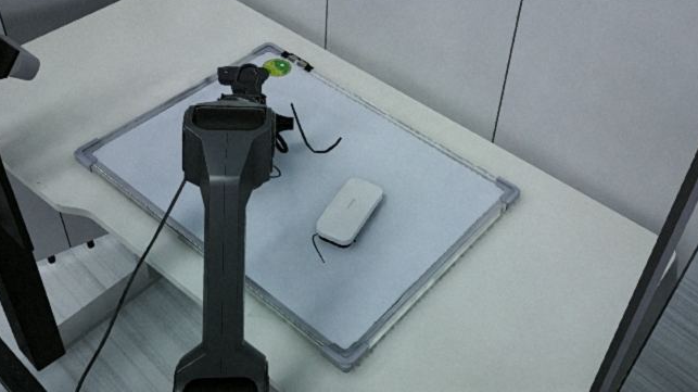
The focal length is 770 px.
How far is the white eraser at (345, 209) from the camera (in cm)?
121.3
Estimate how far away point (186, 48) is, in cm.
152.1
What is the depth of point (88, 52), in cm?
148.0
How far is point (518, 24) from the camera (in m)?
1.27
